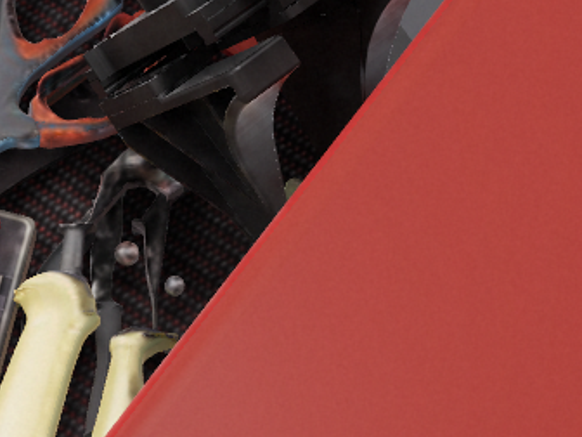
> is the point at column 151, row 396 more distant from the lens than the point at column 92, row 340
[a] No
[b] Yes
[a]
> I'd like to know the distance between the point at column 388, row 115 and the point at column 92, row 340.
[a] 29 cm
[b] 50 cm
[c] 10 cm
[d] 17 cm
[d]
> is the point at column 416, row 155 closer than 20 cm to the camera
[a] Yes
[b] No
[b]
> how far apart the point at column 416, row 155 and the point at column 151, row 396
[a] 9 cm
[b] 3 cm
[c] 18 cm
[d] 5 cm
[a]
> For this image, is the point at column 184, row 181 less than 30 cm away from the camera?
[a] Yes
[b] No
[b]
